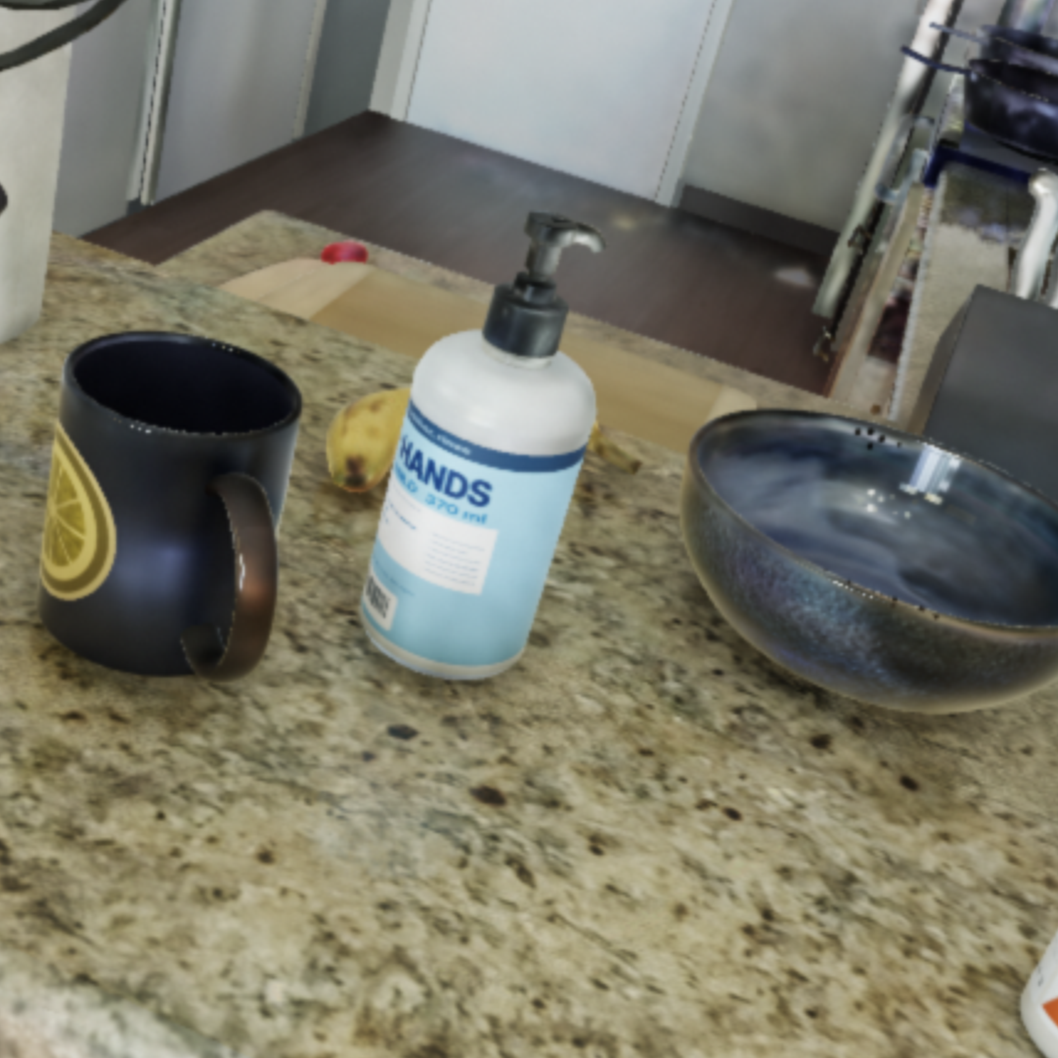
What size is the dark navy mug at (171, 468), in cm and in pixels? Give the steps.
Real size ≈ 12.7 cm
Edge pixels: (144, 674), (190, 333)
Size in the image = √((190 − 144)² + (674 − 333)²) = 344 px
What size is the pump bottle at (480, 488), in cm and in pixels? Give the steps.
Real size ≈ 12.6 cm
Edge pixels: (434, 676), (515, 353)
Size in the image = √((515 − 434)² + (676 − 353)²) = 333 px
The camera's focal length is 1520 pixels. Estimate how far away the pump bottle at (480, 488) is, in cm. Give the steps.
Depth = focal length × real size ÷ size in the image = 1520 × 12.6 ÷ 333 = 57.5 cm
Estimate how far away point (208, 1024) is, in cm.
41.6
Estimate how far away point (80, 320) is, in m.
0.791
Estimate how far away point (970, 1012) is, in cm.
48.8
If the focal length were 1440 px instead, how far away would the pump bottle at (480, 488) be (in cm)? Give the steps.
Depth = focal length × real size ÷ size in the image = 1440 × 12.6 ÷ 333 = 54.5 cm
